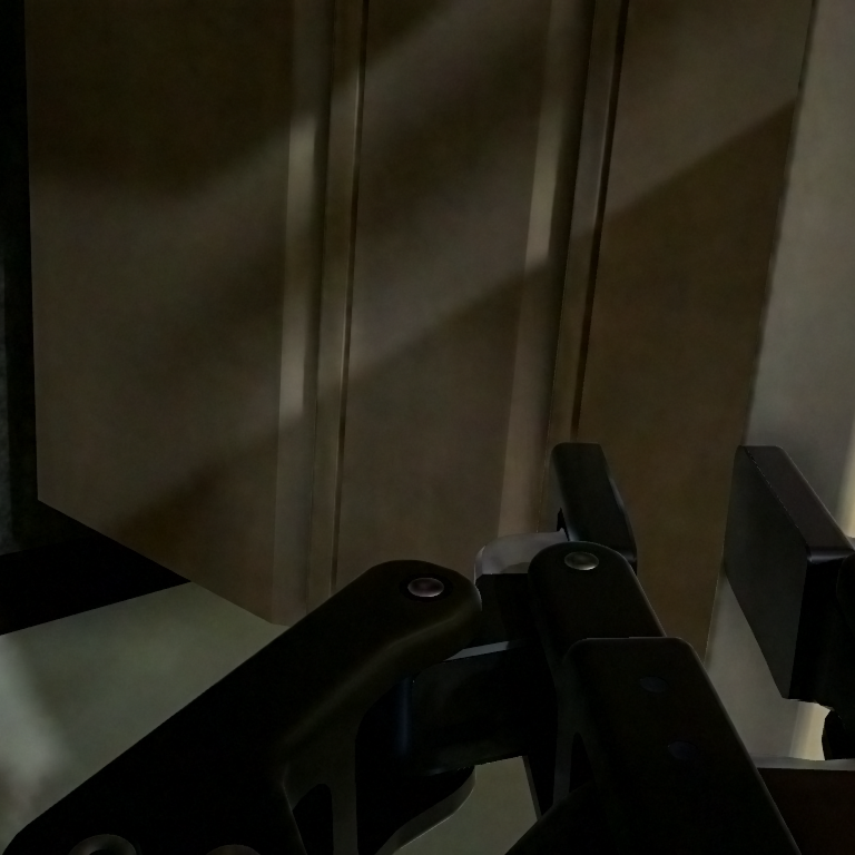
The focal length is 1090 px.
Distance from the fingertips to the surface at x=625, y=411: 27.0 centimetres.
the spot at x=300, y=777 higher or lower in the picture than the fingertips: Lower.
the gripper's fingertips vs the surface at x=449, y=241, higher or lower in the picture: Lower.
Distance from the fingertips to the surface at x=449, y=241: 32.6 centimetres.
